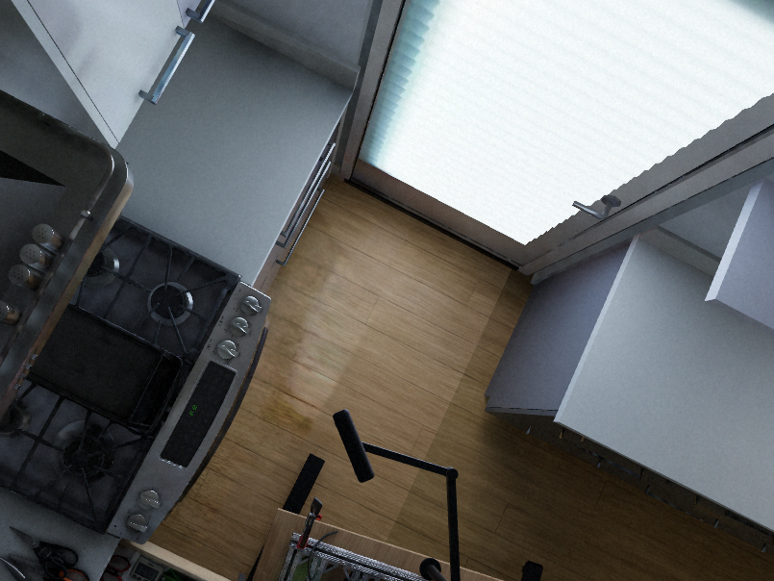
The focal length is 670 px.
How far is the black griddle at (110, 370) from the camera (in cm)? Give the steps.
Real size ≈ 22.3 cm
Endpoints: (91, 408), (131, 333)
Size in the image = √((131 − 91)² + (408 − 333)²) = 85 px
Depth = focal length × real size ÷ size in the image = 670 × 22.3 ÷ 85 = 175.8 cm
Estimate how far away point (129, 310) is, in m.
1.897
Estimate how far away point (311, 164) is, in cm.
197.0
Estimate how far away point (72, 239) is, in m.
1.045
